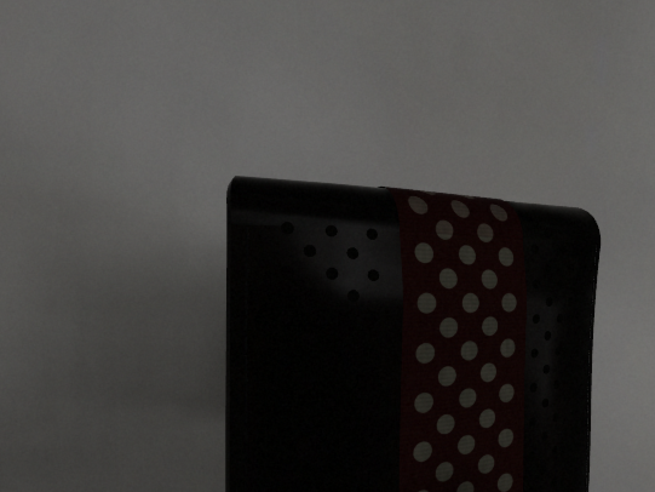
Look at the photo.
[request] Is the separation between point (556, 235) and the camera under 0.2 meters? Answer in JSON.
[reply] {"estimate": true}
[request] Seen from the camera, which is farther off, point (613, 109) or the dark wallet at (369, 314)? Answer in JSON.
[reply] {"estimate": "point (613, 109)"}
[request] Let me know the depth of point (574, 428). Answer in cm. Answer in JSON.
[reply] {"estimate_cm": 10.7}
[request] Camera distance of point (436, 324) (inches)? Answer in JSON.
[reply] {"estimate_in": 3.6}
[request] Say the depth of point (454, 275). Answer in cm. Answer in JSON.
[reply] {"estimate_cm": 9.3}
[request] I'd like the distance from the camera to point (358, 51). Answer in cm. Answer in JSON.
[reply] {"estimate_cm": 25.3}
